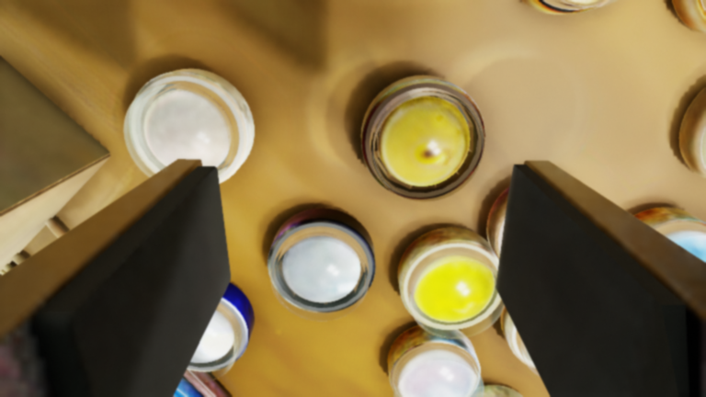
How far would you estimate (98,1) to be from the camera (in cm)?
13.2

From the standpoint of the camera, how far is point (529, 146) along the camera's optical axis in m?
0.148

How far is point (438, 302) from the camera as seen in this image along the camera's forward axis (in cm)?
15.1

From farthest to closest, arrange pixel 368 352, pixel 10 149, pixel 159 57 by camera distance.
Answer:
pixel 368 352 > pixel 159 57 > pixel 10 149

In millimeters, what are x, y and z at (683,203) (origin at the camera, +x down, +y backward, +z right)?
(2, -156, 118)

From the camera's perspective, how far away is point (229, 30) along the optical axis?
0.135m

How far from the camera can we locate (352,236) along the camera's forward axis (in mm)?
148

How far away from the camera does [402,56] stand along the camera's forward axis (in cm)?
13.8

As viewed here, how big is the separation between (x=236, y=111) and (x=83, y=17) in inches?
2.19

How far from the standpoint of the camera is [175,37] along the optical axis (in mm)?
136

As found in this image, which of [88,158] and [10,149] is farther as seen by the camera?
[88,158]

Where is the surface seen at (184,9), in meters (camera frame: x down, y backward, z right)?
(-0.058, -0.133, -0.052)

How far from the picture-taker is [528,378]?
0.186 m

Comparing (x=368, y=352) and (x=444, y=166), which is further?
(x=368, y=352)

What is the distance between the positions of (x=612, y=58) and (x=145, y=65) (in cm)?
14.8

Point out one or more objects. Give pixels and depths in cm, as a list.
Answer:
- silver pot (299, 279): 14.8 cm
- yellow pot (438, 144): 12.9 cm

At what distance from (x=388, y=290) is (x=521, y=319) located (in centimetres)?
10.4

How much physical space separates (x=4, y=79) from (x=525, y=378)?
218 mm
